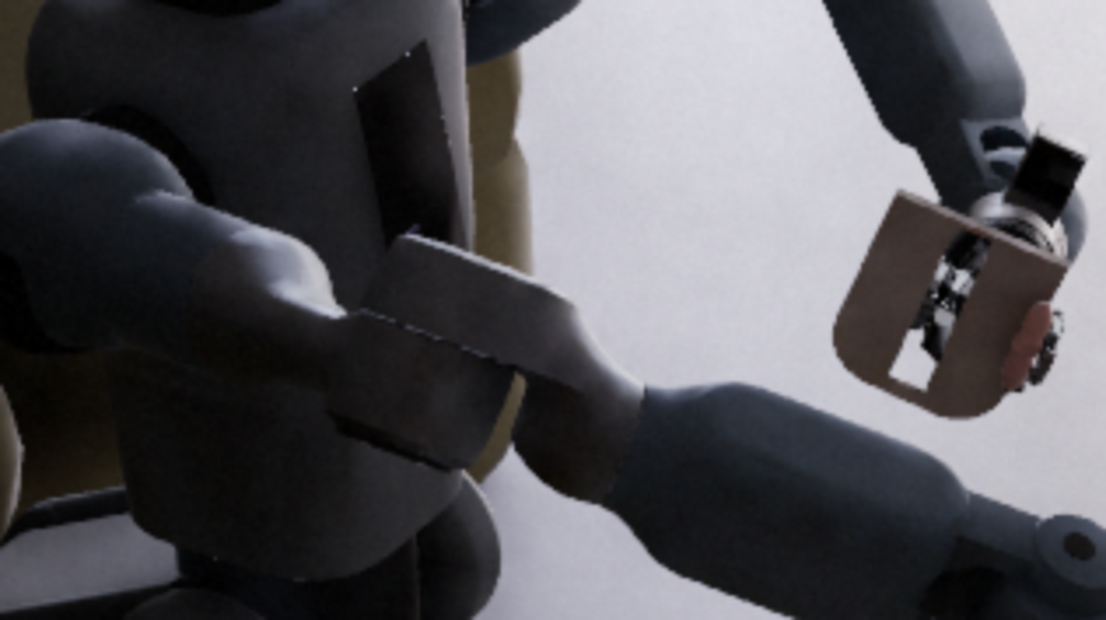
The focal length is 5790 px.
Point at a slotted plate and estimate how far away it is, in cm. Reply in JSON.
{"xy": [866, 327], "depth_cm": 352.8}
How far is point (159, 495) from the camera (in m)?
3.583
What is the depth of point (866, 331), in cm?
353.0
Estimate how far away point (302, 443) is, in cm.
349.8
